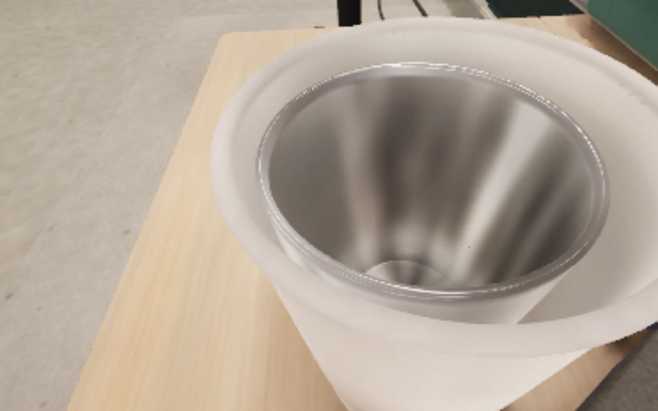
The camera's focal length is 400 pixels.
If I'm looking through this camera, how far away is the point at (x=430, y=114) in m? roughly 0.116 m
What depth does the camera see the point at (x=589, y=294) at in m? roughly 0.088 m
please estimate depth for the point at (x=211, y=353)
(Unit: m) roughly 0.162 m
